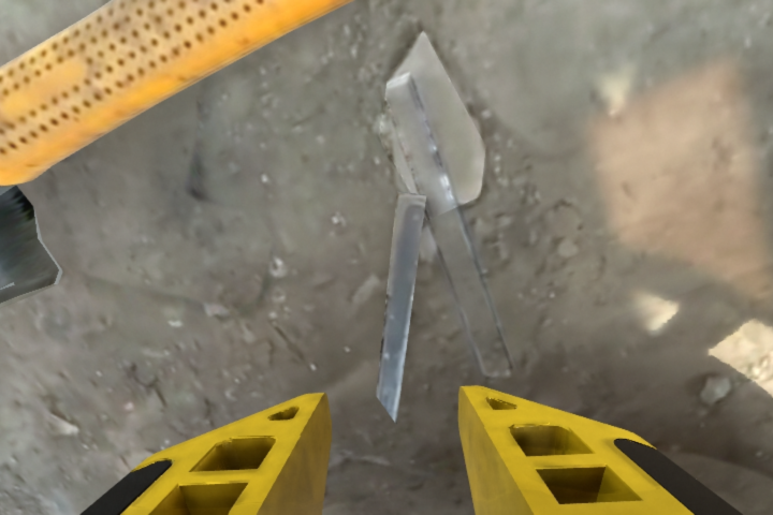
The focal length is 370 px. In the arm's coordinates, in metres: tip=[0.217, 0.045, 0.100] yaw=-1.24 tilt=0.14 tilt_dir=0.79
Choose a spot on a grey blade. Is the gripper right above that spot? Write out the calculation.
Grey blade: pixel (390, 371)
Going straight down, the gripper lands at: (402, 298)
Error right in the picture ≈ -0.007 m
Error up in the picture ≈ -0.037 m
Picture right, in the arm's axes = (cos(yaw), sin(yaw)) = (cos(-1.24), sin(-1.24)) = (0.325, -0.946)
Picture up, in the arm's axes = (-sin(yaw), cos(yaw)) = (0.946, 0.325)
Move = error right × picture right + error up × picture up = -0.007 × (0.325, -0.946) + (-0.037) × (0.946, 0.325) = (-0.037, -0.005) m
New position = tip + move = (0.217, 0.045) + (-0.037, -0.005) = (0.180, 0.040) m
Length of the move = √((-0.037)² + (-0.005)²) = 0.037 m
Lined up (within 0.02 m)? 0.037 ≥ 0.02, so no
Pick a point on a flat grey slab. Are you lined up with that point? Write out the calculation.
Flat grey slab: pixel (424, 103)
Going straight down, the gripper lands at: (402, 298)
Error right in the picture ≈ 0.011 m
Error up in the picture ≈ 0.078 m
Picture right, in the arm's axes = (cos(yaw), sin(yaw)) = (cos(-1.24), sin(-1.24)) = (0.325, -0.946)
Picture up, in the arm's axes = (-sin(yaw), cos(yaw)) = (0.946, 0.325)
Move = error right × picture right + error up × picture up = 0.011 × (0.325, -0.946) + 0.078 × (0.946, 0.325) = (0.077, 0.015) m
New position = tip + move = (0.217, 0.045) + (0.077, 0.015) = (0.294, 0.060) m
Length of the move = √(0.077² + 0.015²) = 0.078 m
Lined up (within 0.02 m)? 0.078 ≥ 0.02, so no
